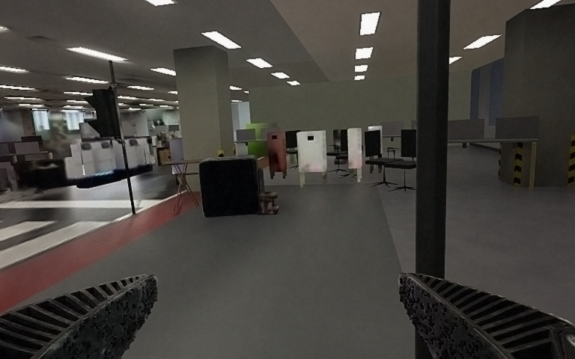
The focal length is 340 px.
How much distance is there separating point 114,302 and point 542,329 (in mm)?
121

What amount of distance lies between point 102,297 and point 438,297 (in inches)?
4.18

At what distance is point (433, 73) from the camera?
19.4 cm

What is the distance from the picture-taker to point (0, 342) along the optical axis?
8.0 centimetres

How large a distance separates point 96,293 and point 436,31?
206 millimetres

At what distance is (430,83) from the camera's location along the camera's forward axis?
0.195 m

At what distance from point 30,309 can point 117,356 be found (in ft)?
0.096

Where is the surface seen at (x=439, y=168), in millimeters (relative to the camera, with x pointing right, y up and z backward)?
(91, 7, -202)

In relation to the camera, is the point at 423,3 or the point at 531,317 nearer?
the point at 531,317

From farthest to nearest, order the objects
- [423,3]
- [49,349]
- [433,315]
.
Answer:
[423,3] > [433,315] > [49,349]

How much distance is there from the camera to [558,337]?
8.5 cm

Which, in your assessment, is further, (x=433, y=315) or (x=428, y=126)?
(x=428, y=126)

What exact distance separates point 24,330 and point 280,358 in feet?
6.362

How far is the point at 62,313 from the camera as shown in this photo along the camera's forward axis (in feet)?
0.324

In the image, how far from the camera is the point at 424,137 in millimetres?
202

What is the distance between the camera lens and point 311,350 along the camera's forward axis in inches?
72.59

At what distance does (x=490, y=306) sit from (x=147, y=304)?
11.5cm

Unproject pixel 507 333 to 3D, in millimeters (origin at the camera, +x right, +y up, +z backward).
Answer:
(56, -39, -86)

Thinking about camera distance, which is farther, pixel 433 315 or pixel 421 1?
pixel 421 1

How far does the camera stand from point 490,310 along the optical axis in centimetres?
9.8

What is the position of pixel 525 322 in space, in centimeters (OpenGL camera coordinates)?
(6.3, -3.8, -9.0)

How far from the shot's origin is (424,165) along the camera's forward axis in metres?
0.205

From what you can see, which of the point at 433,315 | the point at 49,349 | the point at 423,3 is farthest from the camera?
the point at 423,3
